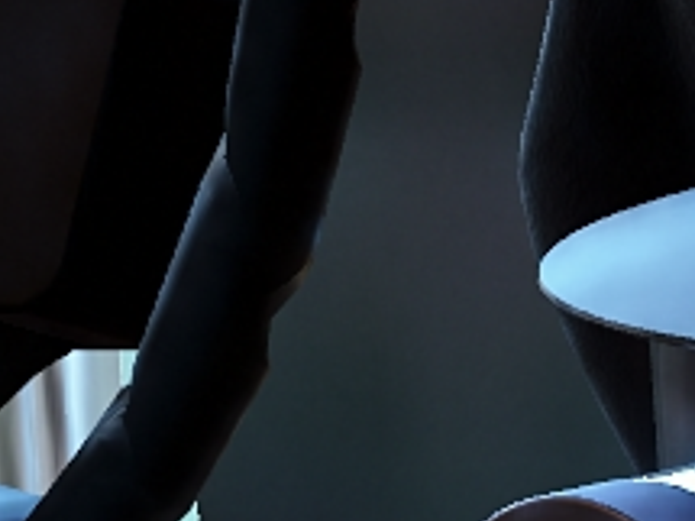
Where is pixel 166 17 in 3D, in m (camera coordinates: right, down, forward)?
(-0.017, -0.023, 0.775)

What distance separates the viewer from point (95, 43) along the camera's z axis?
0.77 metres

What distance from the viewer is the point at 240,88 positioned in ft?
2.30

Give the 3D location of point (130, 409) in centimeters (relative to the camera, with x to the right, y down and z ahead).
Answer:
(-2.0, 1.3, 72.8)

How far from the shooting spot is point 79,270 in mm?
768

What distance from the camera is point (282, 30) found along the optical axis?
694mm

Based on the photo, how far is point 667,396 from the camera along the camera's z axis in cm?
97.4

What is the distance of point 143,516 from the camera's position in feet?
2.41

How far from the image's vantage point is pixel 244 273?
71.2 centimetres

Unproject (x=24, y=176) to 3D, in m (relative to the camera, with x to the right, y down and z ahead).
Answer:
(-0.031, -0.008, 0.772)

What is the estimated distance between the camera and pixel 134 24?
2.533ft

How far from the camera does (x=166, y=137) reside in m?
0.78

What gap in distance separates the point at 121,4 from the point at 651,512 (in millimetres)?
178
